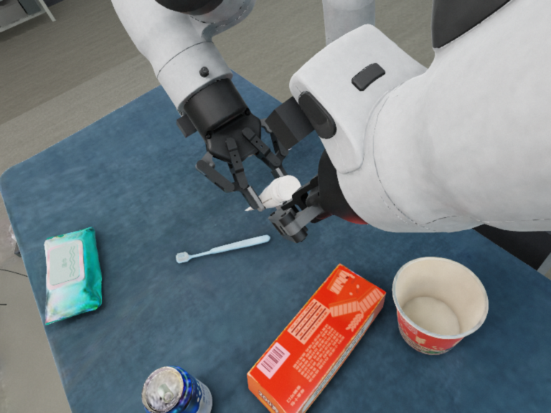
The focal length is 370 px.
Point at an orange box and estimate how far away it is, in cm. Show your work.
Pixel: (346, 321)
Endpoints: (264, 406), (368, 281)
Size in the image = sqrt((368 - 264)**2 + (406 - 281)**2) = 163 px
Real size ~ 23.2 cm
Distance from the camera = focal length * real size / size in the image = 370 * 23.2 / 163 = 52.7 cm
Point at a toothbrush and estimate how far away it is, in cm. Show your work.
Pixel: (224, 248)
Endpoints: (176, 258), (269, 236)
Size in the image = sqrt((269 - 176)**2 + (258 - 236)**2) = 96 px
Real size ~ 18.0 cm
Distance from the camera = focal length * real size / size in the image = 370 * 18.0 / 96 = 69.4 cm
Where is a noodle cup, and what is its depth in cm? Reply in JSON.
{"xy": [443, 293], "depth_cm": 55.9}
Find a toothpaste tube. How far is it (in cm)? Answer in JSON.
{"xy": [267, 192], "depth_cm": 47.5}
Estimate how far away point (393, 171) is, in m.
0.183
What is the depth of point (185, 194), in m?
0.832
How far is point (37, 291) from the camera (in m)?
0.737
